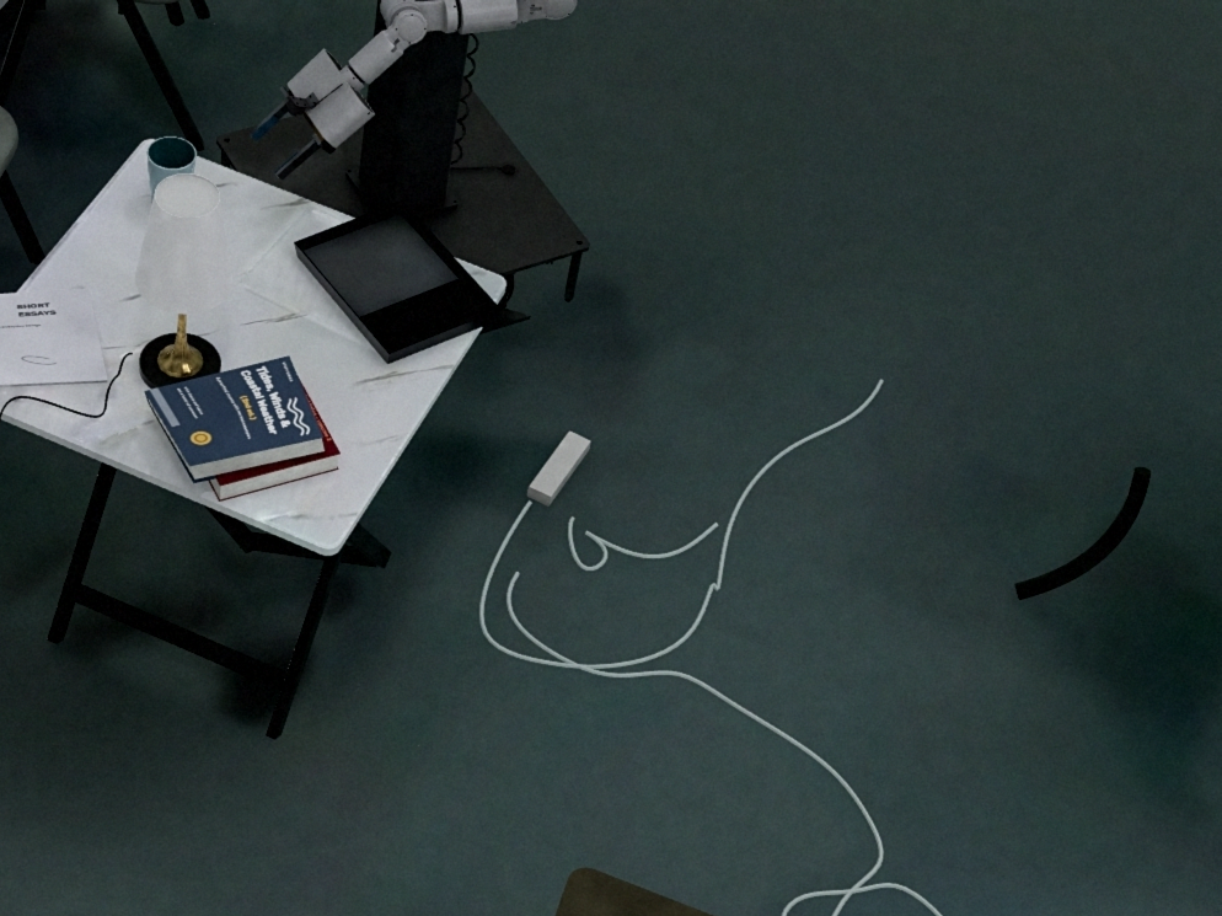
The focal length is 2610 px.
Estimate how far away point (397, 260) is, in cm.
448.4
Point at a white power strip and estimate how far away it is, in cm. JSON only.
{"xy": [564, 461], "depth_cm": 518.6}
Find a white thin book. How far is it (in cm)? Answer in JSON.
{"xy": [12, 338], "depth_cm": 428.2}
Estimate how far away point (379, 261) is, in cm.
447.7
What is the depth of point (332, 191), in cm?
525.8
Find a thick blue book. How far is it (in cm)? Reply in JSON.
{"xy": [251, 413], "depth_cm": 412.5}
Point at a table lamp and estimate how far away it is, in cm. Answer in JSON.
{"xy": [188, 258], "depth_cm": 401.4}
